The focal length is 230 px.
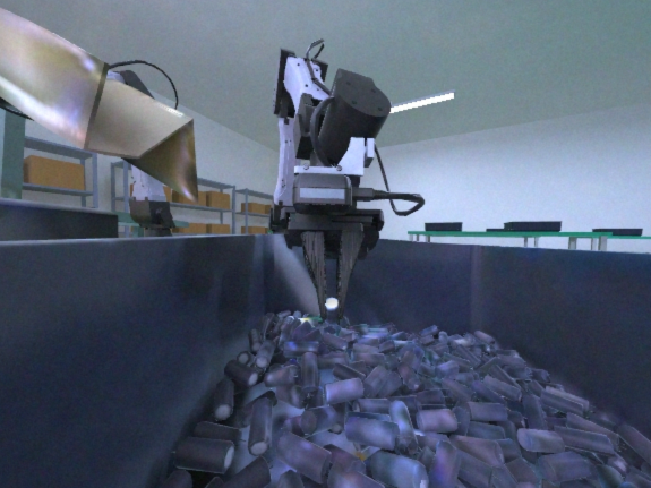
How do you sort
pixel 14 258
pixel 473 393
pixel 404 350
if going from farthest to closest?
pixel 404 350 → pixel 473 393 → pixel 14 258

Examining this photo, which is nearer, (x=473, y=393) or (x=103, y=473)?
(x=103, y=473)

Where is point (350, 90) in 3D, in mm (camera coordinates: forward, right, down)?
(204, 24, -139)

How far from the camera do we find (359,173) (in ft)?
0.546

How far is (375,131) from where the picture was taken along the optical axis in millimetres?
215

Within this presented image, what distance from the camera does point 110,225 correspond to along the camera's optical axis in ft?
0.676

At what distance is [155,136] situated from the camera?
149mm

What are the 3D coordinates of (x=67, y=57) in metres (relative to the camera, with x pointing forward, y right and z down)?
(0.113, -0.121, -0.088)

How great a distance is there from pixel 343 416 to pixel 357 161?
0.178 metres

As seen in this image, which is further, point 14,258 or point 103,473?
point 103,473

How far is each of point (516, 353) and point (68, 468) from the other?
385 millimetres

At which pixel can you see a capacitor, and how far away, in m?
[525, 437], 0.155 m

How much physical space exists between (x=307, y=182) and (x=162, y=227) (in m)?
0.678

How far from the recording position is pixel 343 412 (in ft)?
0.507

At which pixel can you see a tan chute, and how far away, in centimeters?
[117,129], 14.2 centimeters

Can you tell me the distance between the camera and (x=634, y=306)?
0.572 feet

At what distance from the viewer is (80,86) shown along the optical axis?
0.380ft

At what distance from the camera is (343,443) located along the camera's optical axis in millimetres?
143

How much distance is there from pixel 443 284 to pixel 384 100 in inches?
11.18
